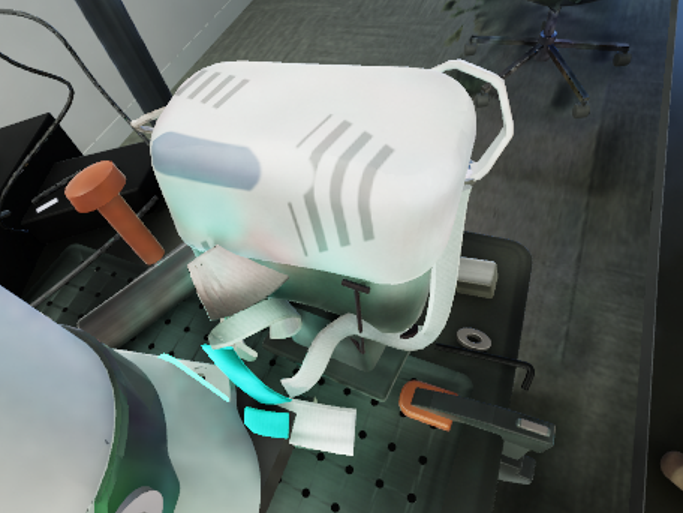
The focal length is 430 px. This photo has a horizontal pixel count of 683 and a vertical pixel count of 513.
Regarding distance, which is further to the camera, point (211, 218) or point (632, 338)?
point (632, 338)

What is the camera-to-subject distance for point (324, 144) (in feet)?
0.632

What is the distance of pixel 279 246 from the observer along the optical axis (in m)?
0.232

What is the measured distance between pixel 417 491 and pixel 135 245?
24.7cm

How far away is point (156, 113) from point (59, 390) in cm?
22.1

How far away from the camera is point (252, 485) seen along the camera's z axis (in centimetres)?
25.7

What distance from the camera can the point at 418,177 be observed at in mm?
185

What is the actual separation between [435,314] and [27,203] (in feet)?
1.563

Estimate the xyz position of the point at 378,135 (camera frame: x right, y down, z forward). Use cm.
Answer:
(1.6, -5.3, 19.5)

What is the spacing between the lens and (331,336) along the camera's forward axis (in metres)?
0.276

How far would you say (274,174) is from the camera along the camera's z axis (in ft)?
0.643

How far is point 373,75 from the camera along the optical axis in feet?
0.714

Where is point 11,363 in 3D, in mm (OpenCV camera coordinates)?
(-93, 30, 115)

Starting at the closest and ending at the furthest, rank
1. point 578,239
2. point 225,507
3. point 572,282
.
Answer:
1. point 225,507
2. point 572,282
3. point 578,239

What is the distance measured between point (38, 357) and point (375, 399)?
25.6 cm

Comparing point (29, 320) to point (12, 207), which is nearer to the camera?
point (29, 320)

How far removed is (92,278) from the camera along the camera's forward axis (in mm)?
448

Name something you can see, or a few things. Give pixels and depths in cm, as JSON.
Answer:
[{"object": "white headset", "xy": [327, 186], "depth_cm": 19.2}]
